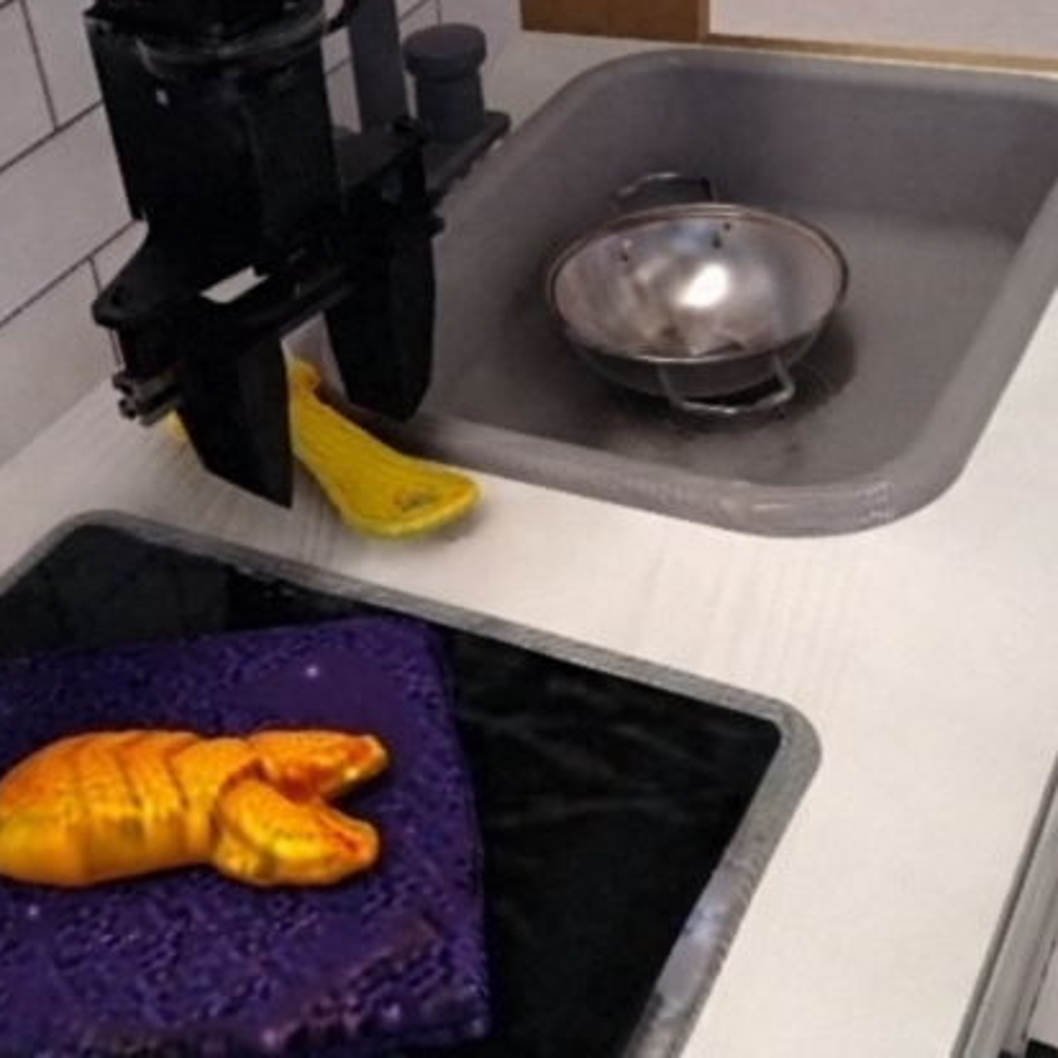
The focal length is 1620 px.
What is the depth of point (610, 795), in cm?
30.6
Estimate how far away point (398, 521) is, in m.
0.380
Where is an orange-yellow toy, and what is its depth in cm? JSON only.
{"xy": [134, 797], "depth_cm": 28.7}
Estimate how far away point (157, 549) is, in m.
0.389
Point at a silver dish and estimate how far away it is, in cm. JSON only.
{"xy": [692, 301], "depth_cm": 54.2}
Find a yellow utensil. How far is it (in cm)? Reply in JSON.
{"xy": [380, 472], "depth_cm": 39.9}
